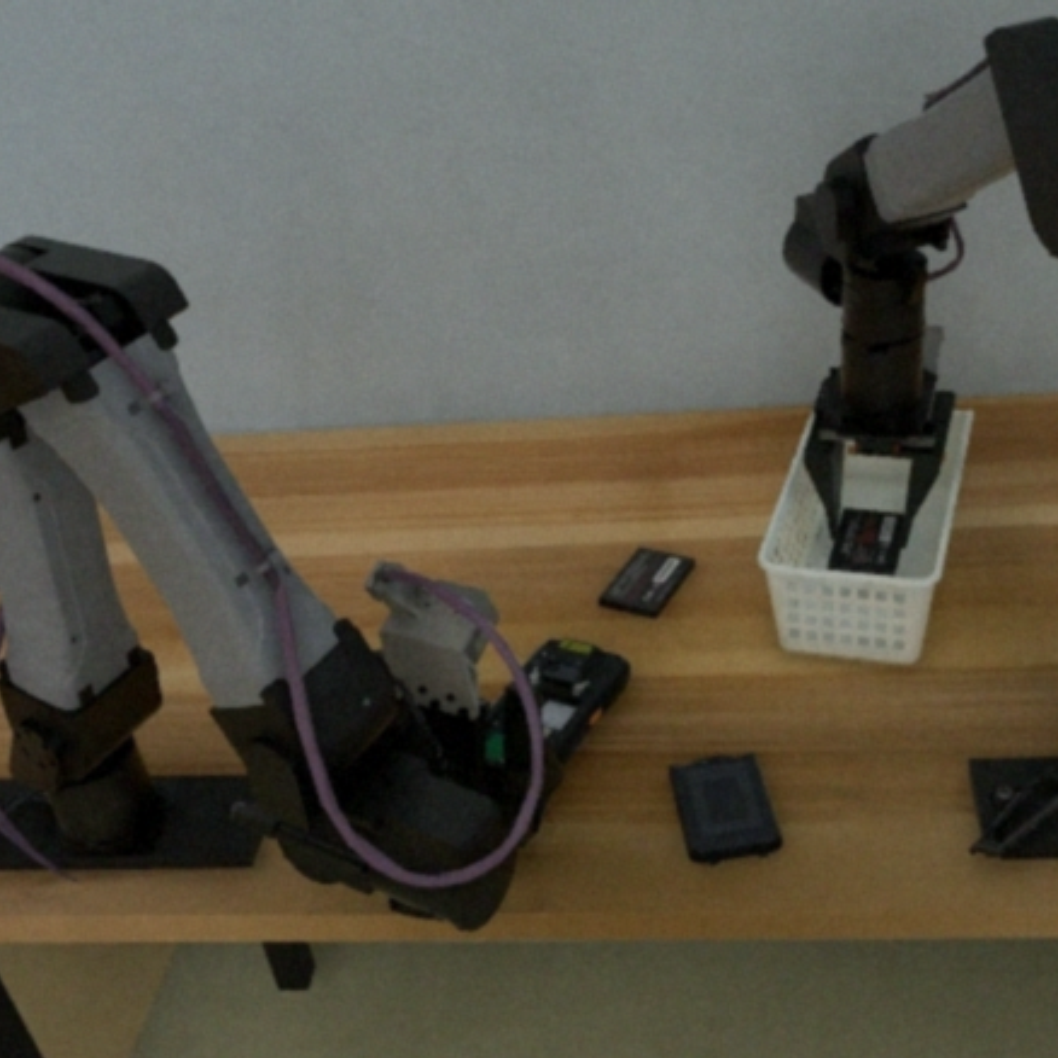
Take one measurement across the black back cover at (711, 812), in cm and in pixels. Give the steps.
Real span ≈ 5.9 cm
Opposite edges: (679, 820), (770, 799)
Span in pixels = √((770 − 679)² + (820 − 799)²) = 93 px
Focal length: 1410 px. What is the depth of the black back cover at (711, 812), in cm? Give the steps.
Depth = focal length × real span / span in pixels = 1410 × 5.9 / 93 = 89.5 cm
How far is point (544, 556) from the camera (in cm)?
114.9
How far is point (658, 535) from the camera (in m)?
1.157
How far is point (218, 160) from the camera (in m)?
1.211
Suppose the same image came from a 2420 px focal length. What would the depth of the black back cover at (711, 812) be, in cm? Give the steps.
Depth = focal length × real span / span in pixels = 2420 × 5.9 / 93 = 153.5 cm
